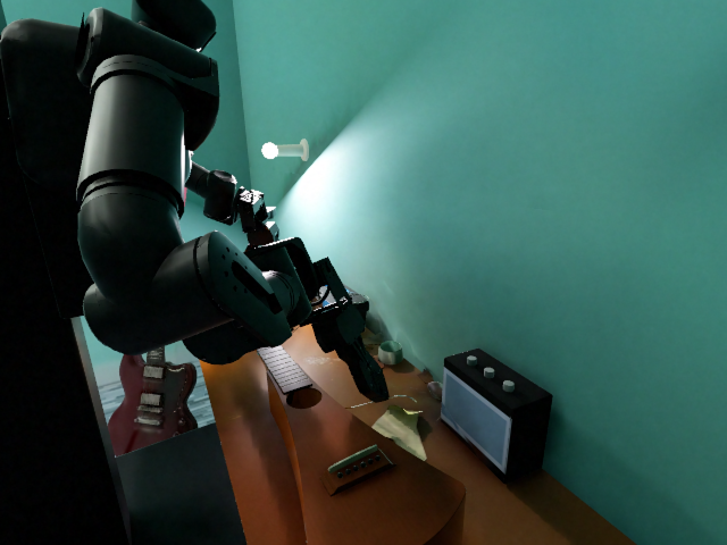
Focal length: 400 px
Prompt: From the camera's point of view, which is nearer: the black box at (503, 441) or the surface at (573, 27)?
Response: surface at (573, 27)

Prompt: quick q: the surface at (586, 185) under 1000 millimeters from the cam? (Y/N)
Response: Y

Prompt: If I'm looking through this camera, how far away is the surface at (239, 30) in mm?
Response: 1800

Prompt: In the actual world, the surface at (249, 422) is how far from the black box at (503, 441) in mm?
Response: 452

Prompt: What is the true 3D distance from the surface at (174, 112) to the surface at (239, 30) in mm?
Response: 1719

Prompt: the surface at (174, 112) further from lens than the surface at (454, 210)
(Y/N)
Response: N

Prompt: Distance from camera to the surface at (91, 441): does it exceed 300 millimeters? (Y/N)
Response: Y

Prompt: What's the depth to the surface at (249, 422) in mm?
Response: 745

